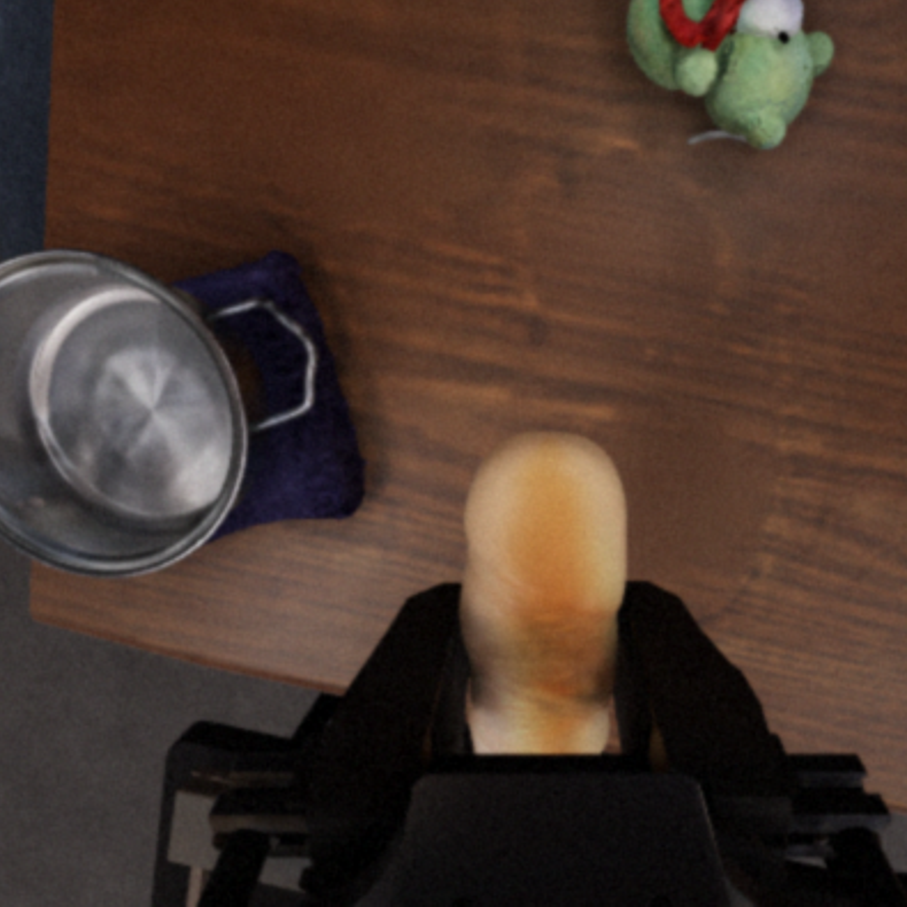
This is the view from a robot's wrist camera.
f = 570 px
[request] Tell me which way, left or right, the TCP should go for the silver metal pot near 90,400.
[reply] left
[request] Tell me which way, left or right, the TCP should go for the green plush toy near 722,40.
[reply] right
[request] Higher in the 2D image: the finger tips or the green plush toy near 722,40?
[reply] the green plush toy near 722,40
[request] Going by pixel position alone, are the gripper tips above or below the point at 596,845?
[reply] above
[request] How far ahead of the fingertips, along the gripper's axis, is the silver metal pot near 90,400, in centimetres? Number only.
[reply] 9.1
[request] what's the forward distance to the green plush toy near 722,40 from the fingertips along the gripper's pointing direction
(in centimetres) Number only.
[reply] 10.9
